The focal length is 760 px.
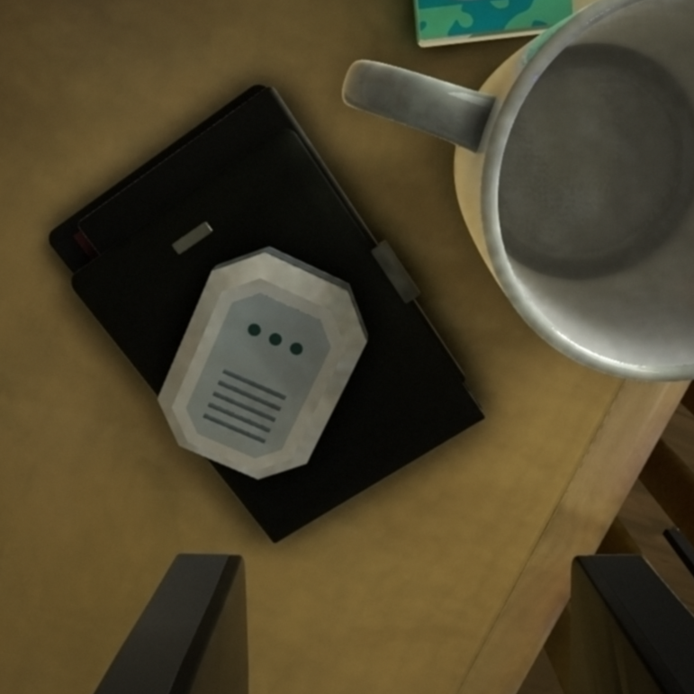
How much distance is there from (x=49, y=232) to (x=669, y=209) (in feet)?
0.60

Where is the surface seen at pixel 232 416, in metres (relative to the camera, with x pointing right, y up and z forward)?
(-0.031, -0.019, 0.206)

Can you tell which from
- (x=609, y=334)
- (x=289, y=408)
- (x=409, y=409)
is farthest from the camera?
(x=409, y=409)

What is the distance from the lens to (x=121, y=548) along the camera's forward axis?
0.863 ft

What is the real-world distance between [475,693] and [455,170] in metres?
0.19

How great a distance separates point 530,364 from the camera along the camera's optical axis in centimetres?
23.8

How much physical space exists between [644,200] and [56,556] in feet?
0.73

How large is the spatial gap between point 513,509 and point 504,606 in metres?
0.04

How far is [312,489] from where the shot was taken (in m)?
0.23

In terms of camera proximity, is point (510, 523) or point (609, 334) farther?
point (510, 523)

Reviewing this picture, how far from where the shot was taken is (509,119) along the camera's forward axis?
0.14m

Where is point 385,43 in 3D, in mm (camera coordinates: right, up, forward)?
(11, 85, 212)

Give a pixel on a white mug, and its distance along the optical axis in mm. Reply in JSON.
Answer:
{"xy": [658, 119], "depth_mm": 210}

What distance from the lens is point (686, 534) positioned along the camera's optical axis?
0.35 m

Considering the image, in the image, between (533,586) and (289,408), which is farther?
(533,586)

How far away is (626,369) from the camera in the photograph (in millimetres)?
151

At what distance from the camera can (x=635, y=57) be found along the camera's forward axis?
0.663 ft

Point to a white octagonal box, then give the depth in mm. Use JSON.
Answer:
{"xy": [247, 396], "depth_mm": 204}

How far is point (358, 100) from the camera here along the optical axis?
157 mm
